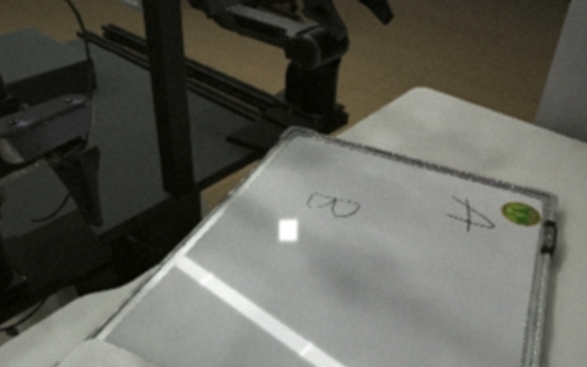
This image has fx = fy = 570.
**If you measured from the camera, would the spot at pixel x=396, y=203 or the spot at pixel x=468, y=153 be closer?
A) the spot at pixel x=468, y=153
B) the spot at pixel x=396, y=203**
B

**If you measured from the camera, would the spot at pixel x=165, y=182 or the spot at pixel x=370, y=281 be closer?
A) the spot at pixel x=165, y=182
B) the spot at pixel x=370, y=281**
B

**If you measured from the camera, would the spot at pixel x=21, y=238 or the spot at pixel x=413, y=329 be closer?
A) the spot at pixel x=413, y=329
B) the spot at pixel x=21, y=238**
A

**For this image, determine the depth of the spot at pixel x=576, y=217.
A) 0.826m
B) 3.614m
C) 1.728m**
A

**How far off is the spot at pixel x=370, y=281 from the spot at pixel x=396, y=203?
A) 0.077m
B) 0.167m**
B

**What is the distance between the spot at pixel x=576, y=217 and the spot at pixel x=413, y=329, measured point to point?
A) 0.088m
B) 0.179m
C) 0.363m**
C

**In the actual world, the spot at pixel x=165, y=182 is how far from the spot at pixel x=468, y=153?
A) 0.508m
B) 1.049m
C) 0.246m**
A

